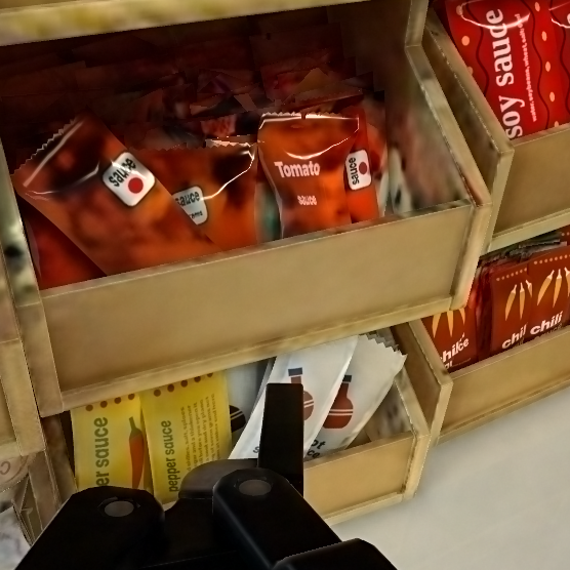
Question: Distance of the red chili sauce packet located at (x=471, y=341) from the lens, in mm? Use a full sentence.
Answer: Along the camera's viewing axis, the red chili sauce packet located at (x=471, y=341) is 441 millimetres out.

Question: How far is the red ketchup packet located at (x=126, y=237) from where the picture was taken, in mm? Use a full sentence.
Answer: The z-distance from the camera to the red ketchup packet located at (x=126, y=237) is 265 millimetres.

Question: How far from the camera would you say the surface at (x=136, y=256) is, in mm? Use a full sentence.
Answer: The surface at (x=136, y=256) lies at roughly 269 millimetres from the camera.

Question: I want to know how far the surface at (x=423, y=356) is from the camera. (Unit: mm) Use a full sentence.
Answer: The surface at (x=423, y=356) lies at roughly 402 millimetres from the camera.

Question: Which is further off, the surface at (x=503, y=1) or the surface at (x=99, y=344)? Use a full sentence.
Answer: Ranking the surface at (x=503, y=1) and the surface at (x=99, y=344) by depth, the farther comes out as the surface at (x=503, y=1).

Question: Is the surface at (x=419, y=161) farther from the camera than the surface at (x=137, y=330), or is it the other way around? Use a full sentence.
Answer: Out of the surface at (x=419, y=161) and the surface at (x=137, y=330), the one further from the camera is the surface at (x=419, y=161).

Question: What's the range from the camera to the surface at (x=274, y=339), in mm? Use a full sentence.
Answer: From the lens, the surface at (x=274, y=339) is about 293 millimetres away.

